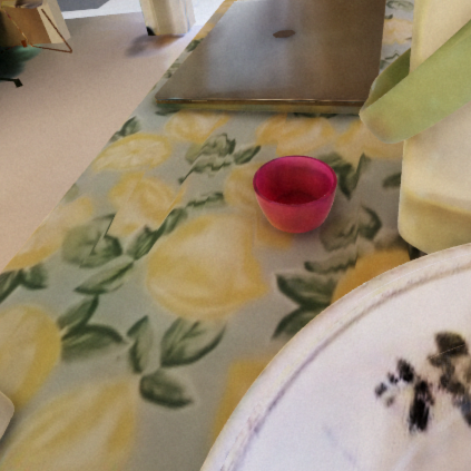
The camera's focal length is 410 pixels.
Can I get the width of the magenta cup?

2.1 in

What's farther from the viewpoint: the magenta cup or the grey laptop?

the grey laptop

